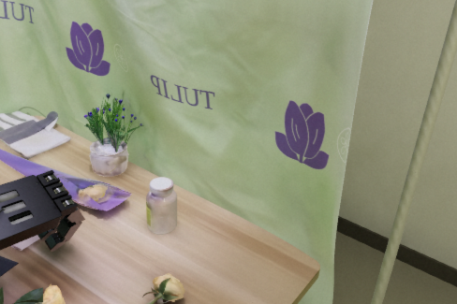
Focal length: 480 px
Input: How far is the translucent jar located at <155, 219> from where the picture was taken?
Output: 40.1 inches
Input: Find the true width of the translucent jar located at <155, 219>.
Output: 2.5 inches
